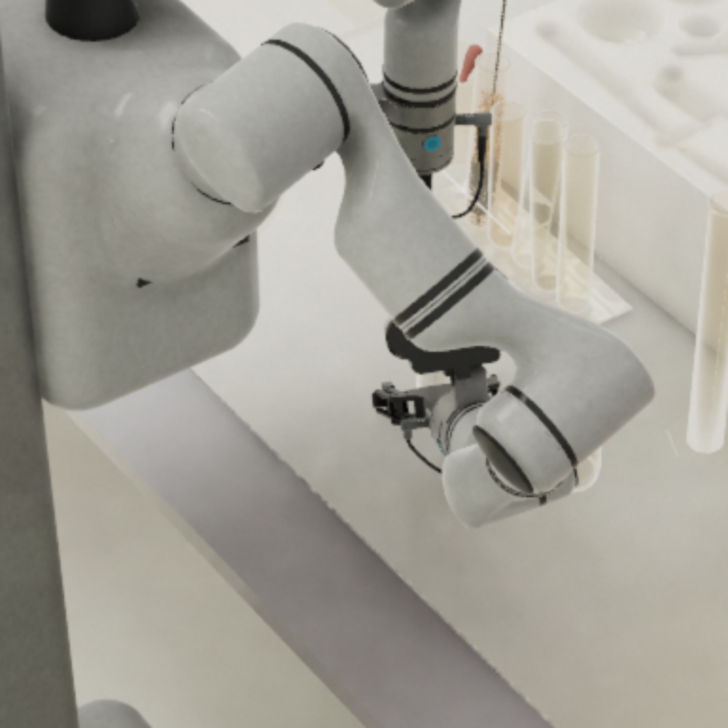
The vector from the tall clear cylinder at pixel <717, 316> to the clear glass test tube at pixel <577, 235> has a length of 0.20 m.
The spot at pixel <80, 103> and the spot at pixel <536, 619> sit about 0.58 m from each other.
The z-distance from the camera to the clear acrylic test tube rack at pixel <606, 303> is 2.39 m.
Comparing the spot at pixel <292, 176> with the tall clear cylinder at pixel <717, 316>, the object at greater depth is the tall clear cylinder at pixel <717, 316>.
